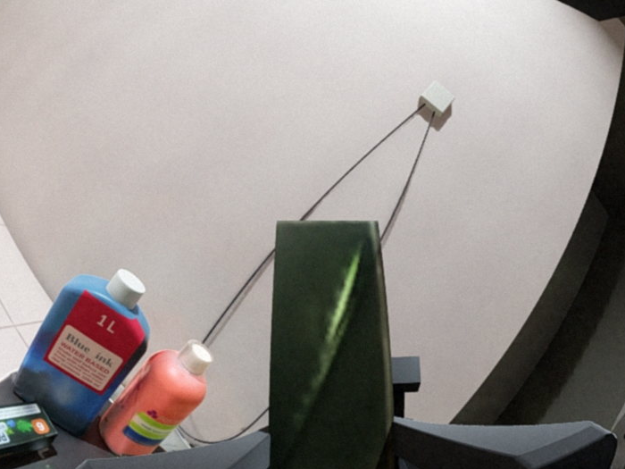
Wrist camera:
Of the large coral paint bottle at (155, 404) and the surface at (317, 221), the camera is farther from the large coral paint bottle at (155, 404).
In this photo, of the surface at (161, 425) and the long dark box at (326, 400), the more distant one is the surface at (161, 425).
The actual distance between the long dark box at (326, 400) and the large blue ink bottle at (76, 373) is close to 30 centimeters.
